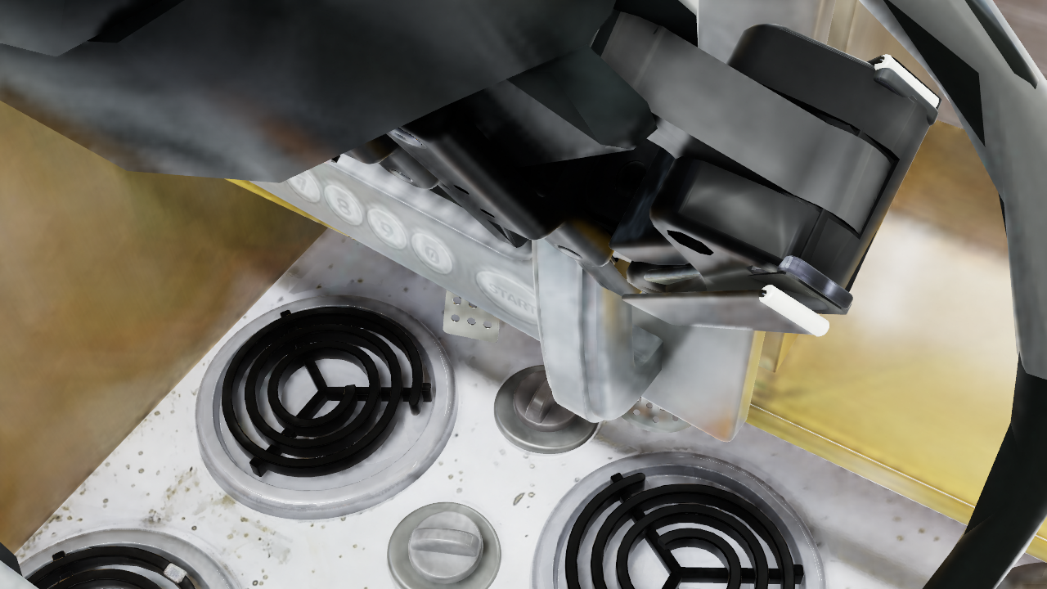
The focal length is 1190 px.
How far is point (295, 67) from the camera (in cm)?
9.4
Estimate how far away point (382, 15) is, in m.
0.09
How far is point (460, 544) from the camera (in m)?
0.55
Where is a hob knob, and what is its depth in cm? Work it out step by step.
Location: (431, 546)
Opposite edges: (408, 547), (483, 547)
Span in the image = 483 - 408 = 75 px
Actual span ≈ 3.5 cm
Depth = focal length * actual span / span in the image = 1190 * 3.5 / 75 = 55.5 cm
